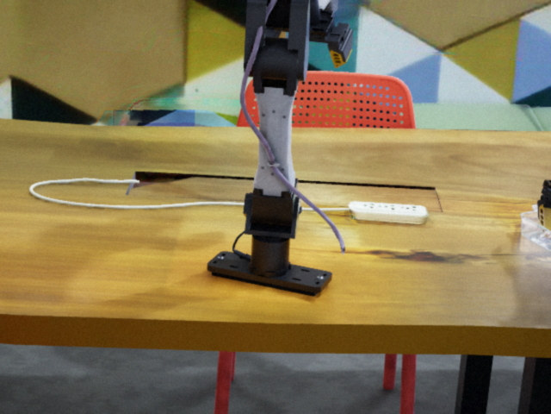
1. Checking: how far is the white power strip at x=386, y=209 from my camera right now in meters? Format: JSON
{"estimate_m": 2.21}
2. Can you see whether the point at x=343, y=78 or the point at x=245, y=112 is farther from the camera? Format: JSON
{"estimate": "point at x=343, y=78"}
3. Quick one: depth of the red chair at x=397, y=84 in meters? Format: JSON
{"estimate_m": 2.81}
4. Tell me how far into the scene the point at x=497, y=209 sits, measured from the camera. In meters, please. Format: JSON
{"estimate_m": 2.30}
